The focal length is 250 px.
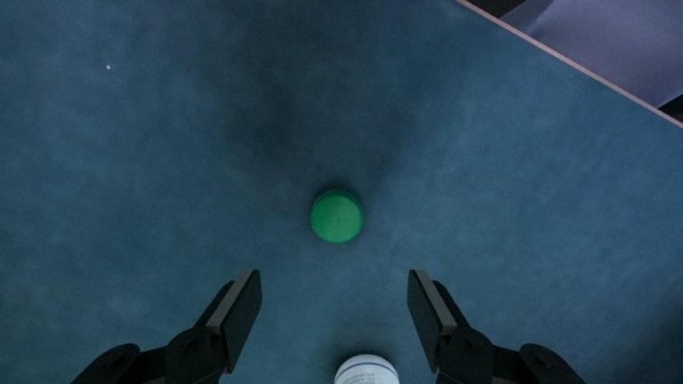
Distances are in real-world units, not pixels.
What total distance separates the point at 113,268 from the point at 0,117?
0.140 meters

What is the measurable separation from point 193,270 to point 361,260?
15.3 centimetres

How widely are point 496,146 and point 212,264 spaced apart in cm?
26.1

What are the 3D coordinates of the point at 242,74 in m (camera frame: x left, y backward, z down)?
(0.072, -0.178, -0.085)

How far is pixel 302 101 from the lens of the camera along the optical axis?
0.183 m

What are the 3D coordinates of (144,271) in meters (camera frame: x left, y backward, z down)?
(0.180, -0.224, 0.073)

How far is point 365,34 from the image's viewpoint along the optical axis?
171 mm

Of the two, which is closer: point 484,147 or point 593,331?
point 484,147

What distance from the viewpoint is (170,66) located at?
17.6 centimetres

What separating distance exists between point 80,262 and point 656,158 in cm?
49.6

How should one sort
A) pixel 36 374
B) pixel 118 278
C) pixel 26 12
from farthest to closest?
pixel 36 374 → pixel 118 278 → pixel 26 12

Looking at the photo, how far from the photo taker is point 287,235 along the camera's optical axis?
21.4 centimetres

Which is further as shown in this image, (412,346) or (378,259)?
(412,346)

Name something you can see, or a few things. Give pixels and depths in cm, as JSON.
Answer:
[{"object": "green cap", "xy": [347, 220], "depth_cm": 19.2}]

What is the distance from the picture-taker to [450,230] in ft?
0.699

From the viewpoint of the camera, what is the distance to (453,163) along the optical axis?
0.645 feet

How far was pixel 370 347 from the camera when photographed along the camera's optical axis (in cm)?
24.9

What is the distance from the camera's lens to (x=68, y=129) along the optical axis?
0.188 m
